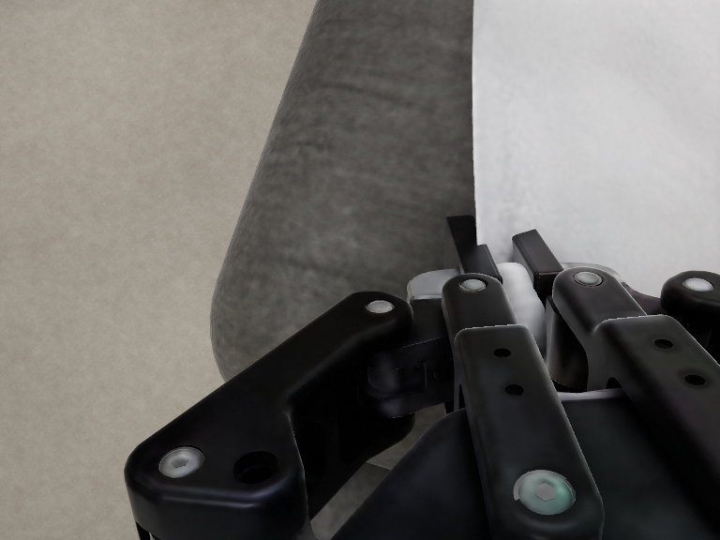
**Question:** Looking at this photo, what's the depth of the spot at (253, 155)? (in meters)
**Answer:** Approximately 0.68 meters

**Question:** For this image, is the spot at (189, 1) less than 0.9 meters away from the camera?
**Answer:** Yes

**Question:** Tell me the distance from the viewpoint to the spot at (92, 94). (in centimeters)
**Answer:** Approximately 68 centimeters

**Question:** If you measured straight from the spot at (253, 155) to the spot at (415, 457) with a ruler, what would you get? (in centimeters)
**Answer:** Approximately 62 centimeters

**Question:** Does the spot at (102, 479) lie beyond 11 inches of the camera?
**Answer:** Yes

